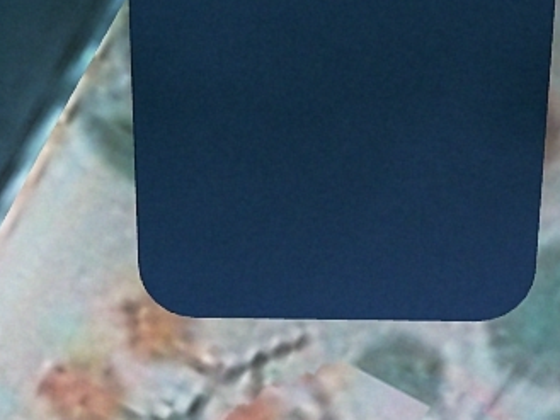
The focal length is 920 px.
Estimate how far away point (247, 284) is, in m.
0.135
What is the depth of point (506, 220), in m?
0.131
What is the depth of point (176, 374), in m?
0.206
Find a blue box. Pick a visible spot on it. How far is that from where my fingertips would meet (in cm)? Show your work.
Where the fingertips would meet: pixel (312, 156), depth ≈ 10.7 cm
Blue box: pixel (259, 104), depth ≈ 12.8 cm
Ahead = object depth − fingertip depth = 12.8 − 10.7 = 2.1 cm
Right of the fingertips ≈ -0.7 cm
Down from the fingertips ≈ -0.6 cm
Straight-line distance = √(ahead² + right² + down²) = √(2.1² + (-0.7)² + (-0.6)²) = 2.3 cm
